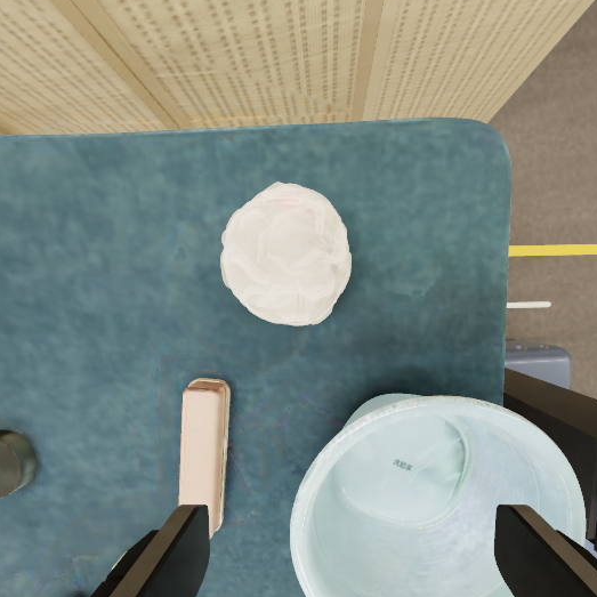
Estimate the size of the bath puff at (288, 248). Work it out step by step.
Physical size ≈ 12.0 cm
Endpoints: (256, 314), (317, 192)
Size in the image = √((317 - 256)² + (314 - 192)²) = 136 px
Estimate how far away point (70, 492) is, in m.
0.293
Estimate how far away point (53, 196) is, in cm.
26.1
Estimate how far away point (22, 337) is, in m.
0.275
